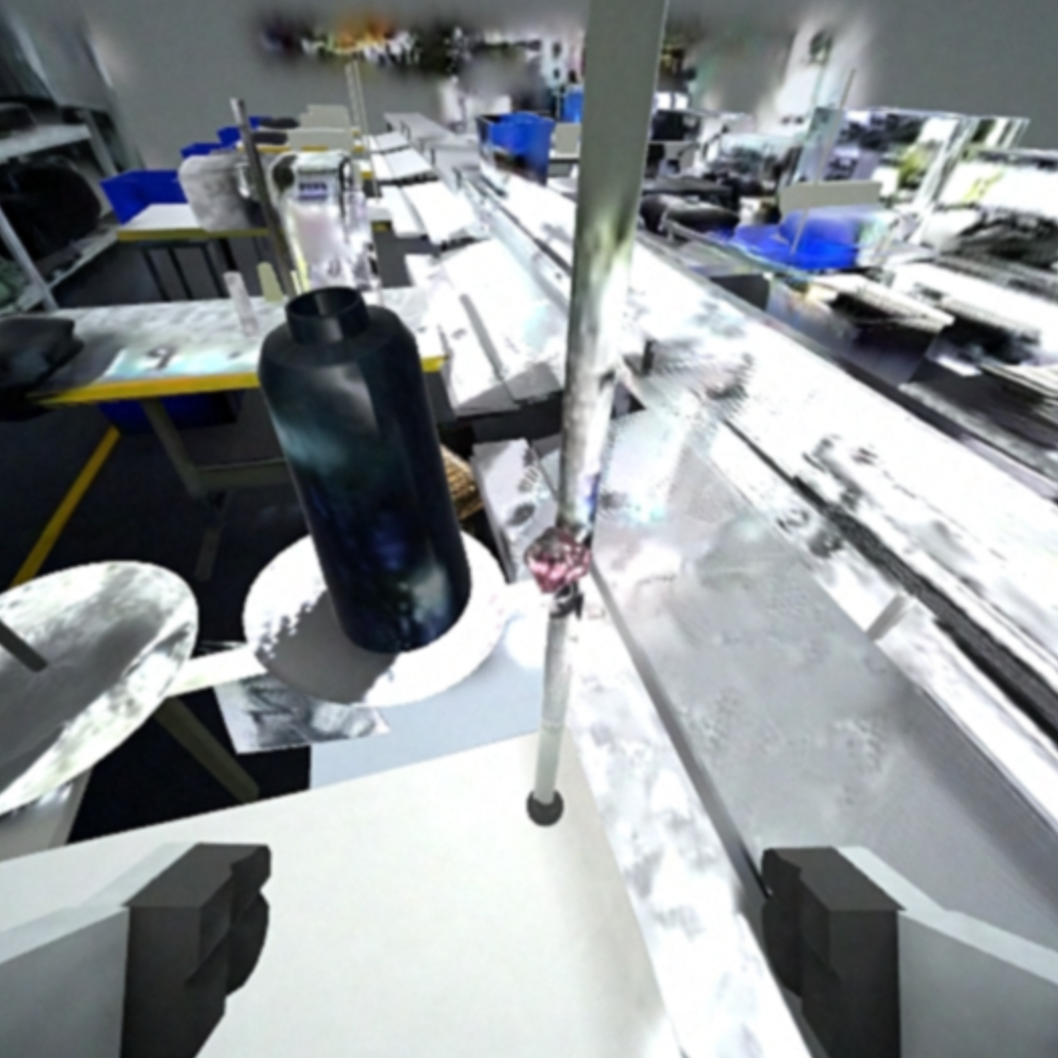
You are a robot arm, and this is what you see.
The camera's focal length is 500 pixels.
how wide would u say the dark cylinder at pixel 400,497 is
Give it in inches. around 2.0 inches
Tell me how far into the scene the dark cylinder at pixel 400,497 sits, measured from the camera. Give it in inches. around 6.9 inches
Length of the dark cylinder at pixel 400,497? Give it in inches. around 5.5 inches
